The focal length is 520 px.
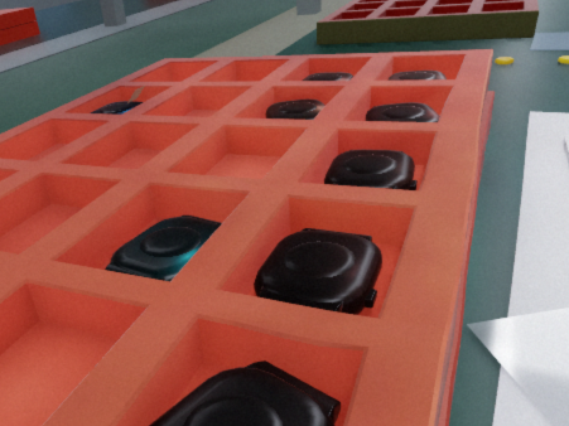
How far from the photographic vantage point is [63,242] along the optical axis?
0.644 ft

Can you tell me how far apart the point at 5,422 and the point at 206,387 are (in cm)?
6.2

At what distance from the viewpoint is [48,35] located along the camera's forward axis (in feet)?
4.193

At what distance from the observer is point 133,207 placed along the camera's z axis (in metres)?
0.233

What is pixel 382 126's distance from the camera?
0.973ft

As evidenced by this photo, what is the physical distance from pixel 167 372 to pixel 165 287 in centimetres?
3.5

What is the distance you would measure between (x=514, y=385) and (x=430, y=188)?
83 mm

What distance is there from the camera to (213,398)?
5.14 inches

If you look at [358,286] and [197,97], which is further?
[197,97]

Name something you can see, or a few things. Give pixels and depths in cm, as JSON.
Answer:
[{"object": "red tray", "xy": [498, 19], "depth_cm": 77.8}]

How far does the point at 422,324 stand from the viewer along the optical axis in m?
0.147

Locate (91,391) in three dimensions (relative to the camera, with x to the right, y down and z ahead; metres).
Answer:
(-0.049, 0.046, 0.125)

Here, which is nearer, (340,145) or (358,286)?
(358,286)

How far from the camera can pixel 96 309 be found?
16.7 centimetres

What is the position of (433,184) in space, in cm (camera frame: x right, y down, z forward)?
(5.9, -1.1, 22.8)

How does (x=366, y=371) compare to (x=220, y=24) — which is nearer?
(x=366, y=371)

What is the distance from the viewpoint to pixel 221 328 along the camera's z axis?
152mm

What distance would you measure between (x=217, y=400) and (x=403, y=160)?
175 mm
